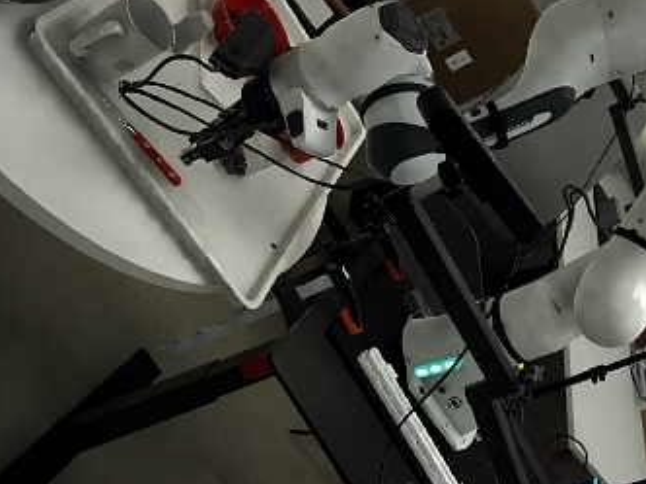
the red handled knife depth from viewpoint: 119.6 centimeters.
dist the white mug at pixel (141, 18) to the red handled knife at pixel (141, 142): 16.0 centimeters.
